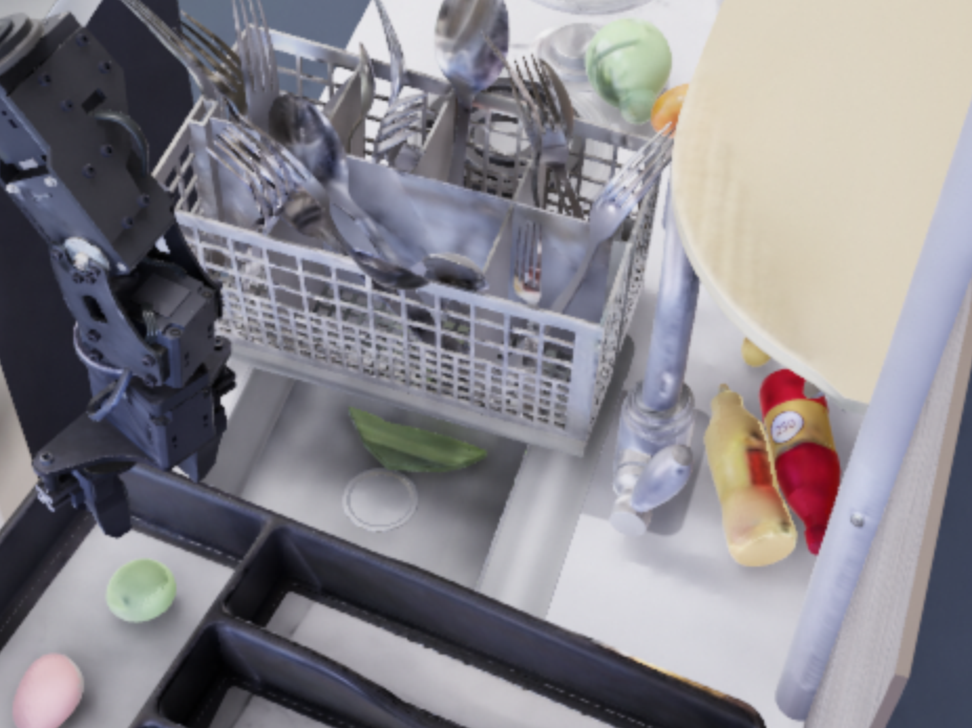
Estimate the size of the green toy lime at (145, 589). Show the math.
Actual size ~ 3.3 cm
Endpoints: (107, 589), (176, 589)
Size in pixels = 176 - 107 = 69 px
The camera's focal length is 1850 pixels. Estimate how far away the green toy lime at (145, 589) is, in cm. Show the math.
Distance from the camera = focal length * actual size / size in pixels = 1850 * 3.3 / 69 = 88.5 cm
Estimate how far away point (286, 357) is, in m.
1.006
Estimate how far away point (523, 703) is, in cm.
91.9
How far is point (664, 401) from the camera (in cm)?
94.6
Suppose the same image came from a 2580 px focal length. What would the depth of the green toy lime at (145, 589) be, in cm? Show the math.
Distance from the camera = focal length * actual size / size in pixels = 2580 * 3.3 / 69 = 123.4 cm
